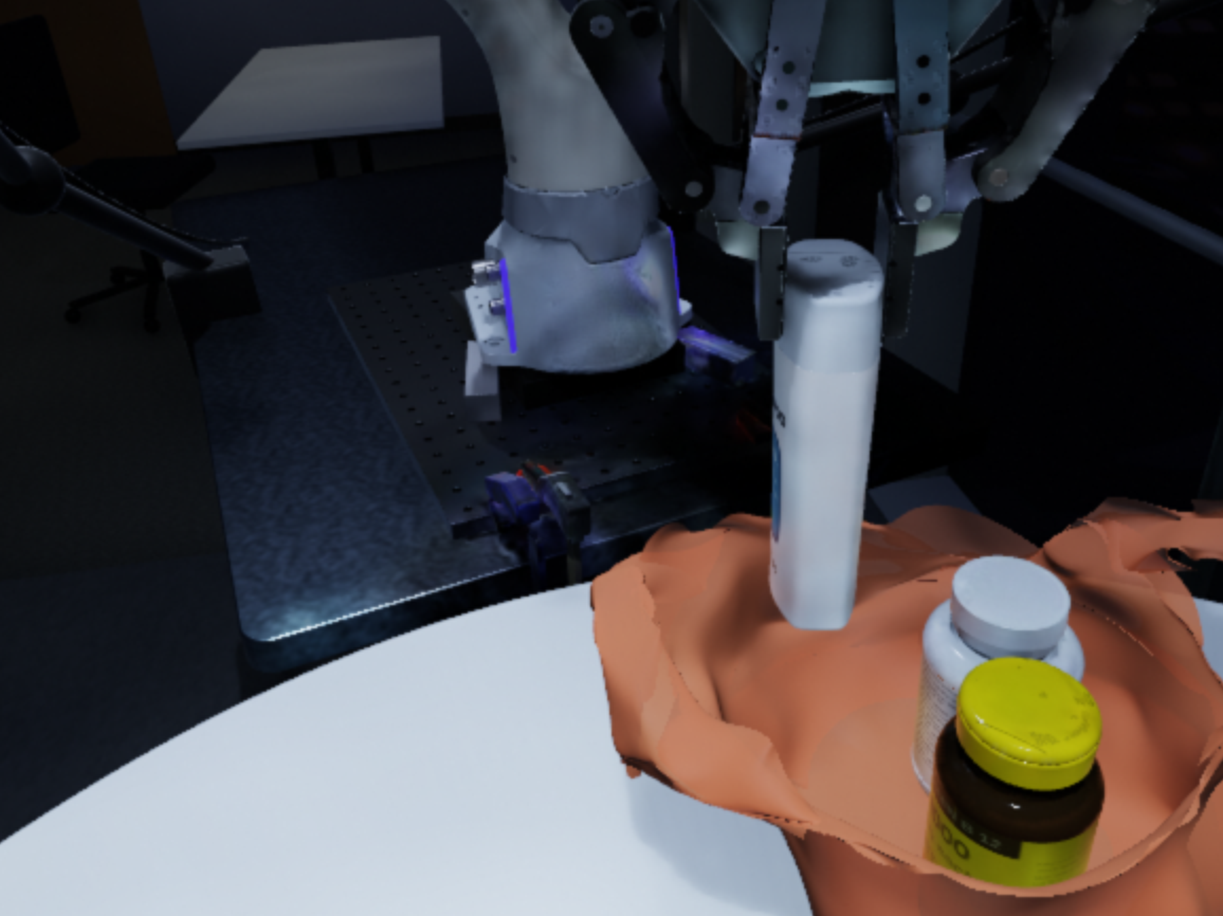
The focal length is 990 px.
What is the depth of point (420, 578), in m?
0.628
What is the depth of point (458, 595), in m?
0.625
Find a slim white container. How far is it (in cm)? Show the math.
Position in the image: (811, 544)
Edge pixels: (772, 483), (865, 493)
Size in pixels = √((865 - 772)² + (493 - 483)²) = 94 px
Physical size ≈ 2.9 cm
Distance = focal length × physical size / size in pixels = 990 × 2.9 / 94 = 30.5 cm
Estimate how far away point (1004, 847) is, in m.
0.297
